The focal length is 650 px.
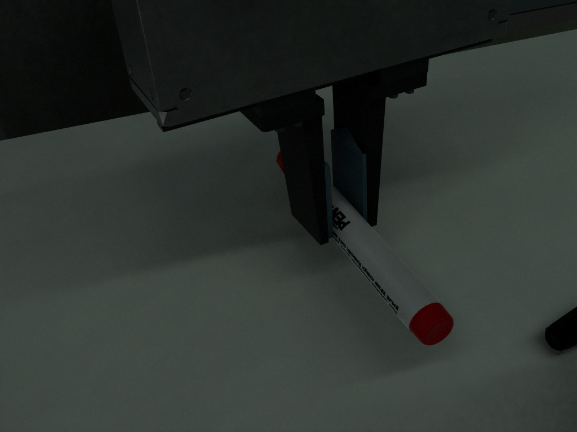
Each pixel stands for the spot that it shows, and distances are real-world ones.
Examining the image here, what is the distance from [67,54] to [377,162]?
1.129 ft

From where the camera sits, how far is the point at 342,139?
0.292 meters

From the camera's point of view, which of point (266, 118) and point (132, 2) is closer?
point (132, 2)

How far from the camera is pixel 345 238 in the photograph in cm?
28.5

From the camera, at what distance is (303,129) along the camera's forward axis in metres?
0.258

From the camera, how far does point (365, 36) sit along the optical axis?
0.242 metres

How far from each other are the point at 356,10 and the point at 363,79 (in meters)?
0.037

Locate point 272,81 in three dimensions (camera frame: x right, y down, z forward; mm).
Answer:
(-6, -49, 233)

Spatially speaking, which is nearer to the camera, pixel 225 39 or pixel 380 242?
pixel 225 39

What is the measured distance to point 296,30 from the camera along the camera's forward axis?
0.747ft

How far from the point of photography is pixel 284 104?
0.801 ft

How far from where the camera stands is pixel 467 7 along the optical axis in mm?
256

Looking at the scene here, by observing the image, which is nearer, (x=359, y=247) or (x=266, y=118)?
(x=266, y=118)

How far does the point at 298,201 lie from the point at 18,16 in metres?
0.324

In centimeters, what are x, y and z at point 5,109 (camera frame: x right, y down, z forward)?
(-24.6, -9.3, 56.5)

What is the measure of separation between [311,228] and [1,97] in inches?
14.98

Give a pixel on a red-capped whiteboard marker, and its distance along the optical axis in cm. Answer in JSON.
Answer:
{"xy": [387, 277], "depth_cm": 26.4}

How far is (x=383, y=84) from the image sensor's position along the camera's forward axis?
260 mm
